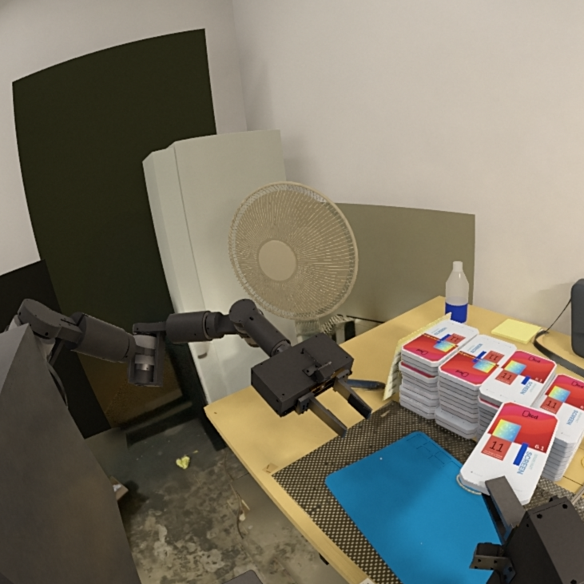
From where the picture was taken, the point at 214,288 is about one hundred forty-three centimetres away.
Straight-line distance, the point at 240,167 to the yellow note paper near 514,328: one hundred fourteen centimetres.
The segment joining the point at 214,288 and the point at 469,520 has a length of one hundred twenty-three centimetres.
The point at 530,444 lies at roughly thirty-four centimetres from the camera.
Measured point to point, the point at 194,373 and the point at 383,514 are one hundred fifty-three centimetres apart.
